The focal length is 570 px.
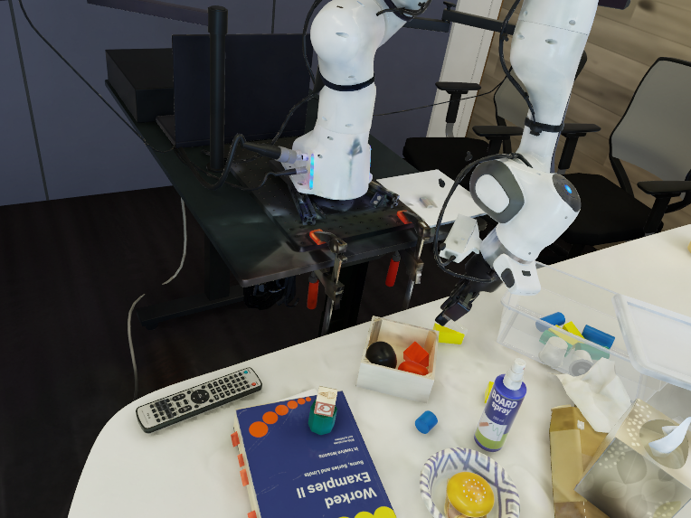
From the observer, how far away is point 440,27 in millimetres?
1493

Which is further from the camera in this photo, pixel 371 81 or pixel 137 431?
pixel 371 81

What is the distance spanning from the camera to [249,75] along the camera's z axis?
53.47 inches

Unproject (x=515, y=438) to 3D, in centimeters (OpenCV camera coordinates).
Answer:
(29.2, 31.0, 98.6)

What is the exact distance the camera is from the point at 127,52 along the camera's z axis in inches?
63.34

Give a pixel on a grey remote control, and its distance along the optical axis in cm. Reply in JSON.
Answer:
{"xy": [228, 385], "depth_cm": 96.7}

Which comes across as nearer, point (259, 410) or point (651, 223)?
point (259, 410)

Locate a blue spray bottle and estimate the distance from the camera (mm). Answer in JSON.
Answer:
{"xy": [492, 431], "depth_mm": 925}

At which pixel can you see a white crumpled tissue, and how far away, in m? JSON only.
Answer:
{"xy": [601, 381], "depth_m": 1.041}

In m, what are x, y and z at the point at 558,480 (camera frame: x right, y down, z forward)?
(0.329, 0.343, 0.885)

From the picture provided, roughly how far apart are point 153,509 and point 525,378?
701mm

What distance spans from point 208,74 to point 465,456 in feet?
3.20

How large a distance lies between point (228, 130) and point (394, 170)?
425 mm

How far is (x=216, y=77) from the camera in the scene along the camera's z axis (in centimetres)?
118.5

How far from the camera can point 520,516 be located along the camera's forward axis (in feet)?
2.84

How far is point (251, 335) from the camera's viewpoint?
216.9 cm

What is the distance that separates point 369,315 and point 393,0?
151.6 centimetres

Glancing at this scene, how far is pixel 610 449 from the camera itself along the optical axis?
0.79m

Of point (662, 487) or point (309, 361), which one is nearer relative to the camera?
point (662, 487)

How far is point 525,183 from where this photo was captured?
92.9cm

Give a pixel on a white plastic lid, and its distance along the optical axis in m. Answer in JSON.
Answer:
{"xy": [651, 340], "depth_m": 1.052}
